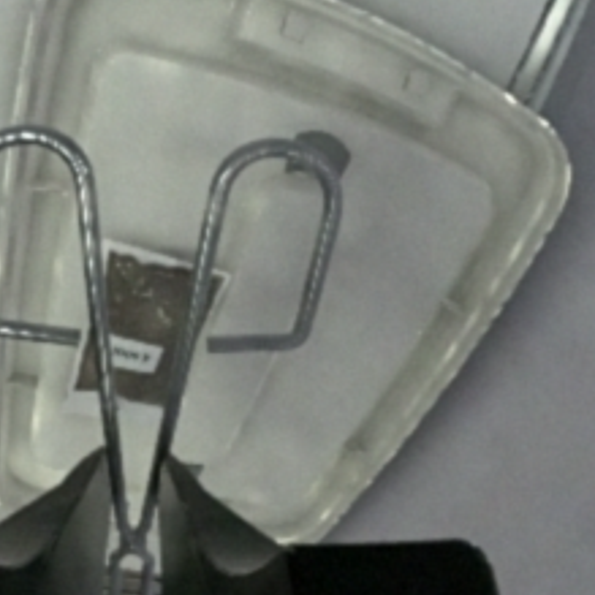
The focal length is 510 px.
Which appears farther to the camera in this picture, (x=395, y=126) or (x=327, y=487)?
(x=327, y=487)

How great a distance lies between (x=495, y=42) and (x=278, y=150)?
15.1 centimetres

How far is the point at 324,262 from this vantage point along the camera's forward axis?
0.114 meters

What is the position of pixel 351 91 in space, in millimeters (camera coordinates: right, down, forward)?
(25, -81, 192)

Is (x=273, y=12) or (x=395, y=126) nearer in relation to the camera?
(x=273, y=12)

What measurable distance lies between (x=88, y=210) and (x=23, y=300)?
133 millimetres

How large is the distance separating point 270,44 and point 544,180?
131mm

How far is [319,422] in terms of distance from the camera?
0.266 meters

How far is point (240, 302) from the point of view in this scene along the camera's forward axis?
0.695ft

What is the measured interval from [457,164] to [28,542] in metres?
0.212

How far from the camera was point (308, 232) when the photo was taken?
0.202 metres

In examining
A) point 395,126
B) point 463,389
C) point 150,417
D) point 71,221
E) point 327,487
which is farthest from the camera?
point 327,487

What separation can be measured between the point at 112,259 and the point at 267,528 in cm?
22.1

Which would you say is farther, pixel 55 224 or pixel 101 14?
pixel 55 224

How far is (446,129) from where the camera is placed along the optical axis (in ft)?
0.682

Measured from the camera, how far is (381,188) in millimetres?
206

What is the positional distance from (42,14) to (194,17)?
0.052 metres

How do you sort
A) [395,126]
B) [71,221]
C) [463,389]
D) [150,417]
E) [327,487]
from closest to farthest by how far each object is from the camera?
1. [71,221]
2. [395,126]
3. [150,417]
4. [463,389]
5. [327,487]

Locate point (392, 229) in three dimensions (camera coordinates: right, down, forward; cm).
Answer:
(4.1, -2.9, 21.6)

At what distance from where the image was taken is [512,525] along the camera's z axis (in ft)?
0.665

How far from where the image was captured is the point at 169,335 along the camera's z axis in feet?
0.686

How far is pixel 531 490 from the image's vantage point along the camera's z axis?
0.663 feet

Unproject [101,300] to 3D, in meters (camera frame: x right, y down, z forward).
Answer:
(-0.042, 0.000, 0.105)
